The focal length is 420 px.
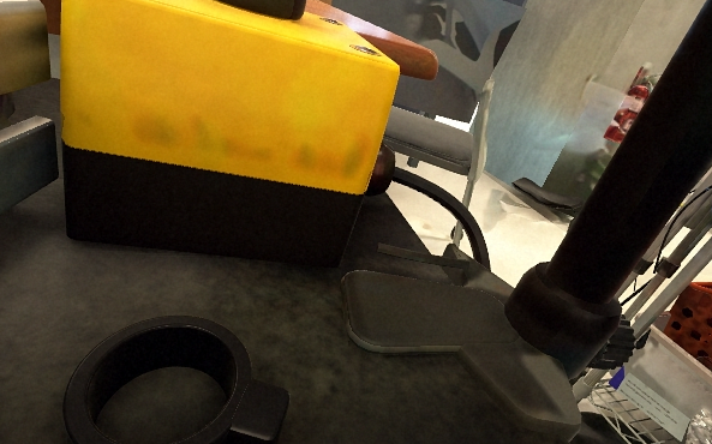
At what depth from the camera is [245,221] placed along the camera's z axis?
0.11m

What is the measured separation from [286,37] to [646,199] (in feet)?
0.28

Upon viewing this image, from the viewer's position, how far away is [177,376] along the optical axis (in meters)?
0.08

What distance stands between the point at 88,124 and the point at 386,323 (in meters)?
0.08

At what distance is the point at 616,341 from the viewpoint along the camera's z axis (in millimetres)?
122

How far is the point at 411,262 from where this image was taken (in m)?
0.14

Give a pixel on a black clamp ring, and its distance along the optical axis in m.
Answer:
(180, 337), 0.075 m

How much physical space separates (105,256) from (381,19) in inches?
36.50

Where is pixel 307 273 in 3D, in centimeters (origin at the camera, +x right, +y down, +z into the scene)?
(-1.4, 1.4, 11.6)

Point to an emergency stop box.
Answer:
[215, 139]

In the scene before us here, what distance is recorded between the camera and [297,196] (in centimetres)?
10.6

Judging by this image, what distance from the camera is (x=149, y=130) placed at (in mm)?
89

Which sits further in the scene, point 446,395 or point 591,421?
point 591,421

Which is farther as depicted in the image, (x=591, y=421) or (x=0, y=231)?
(x=591, y=421)

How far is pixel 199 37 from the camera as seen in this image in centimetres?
8.5

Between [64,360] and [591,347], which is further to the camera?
[591,347]

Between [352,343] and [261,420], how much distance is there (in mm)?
38

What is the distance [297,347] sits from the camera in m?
0.09

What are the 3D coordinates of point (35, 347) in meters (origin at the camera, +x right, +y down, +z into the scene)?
(-0.059, 0.023, 0.073)
